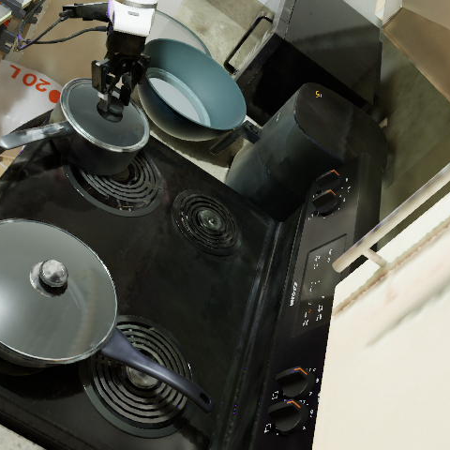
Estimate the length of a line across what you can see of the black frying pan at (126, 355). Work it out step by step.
Physical size: about 19.2 cm
Opposite edges: (107, 341), (211, 397)
Apparent size = sqrt((211 - 107)^2 + (397 - 341)^2) = 118 px
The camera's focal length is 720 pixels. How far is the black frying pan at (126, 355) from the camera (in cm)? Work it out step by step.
Depth = focal length * physical size / apparent size = 720 * 19.2 / 118 = 117.2 cm
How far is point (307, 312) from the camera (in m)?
1.271
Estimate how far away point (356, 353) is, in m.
0.663
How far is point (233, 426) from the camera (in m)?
1.273
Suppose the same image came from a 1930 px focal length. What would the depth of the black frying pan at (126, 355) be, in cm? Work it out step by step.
Depth = focal length * physical size / apparent size = 1930 * 19.2 / 118 = 314.0 cm
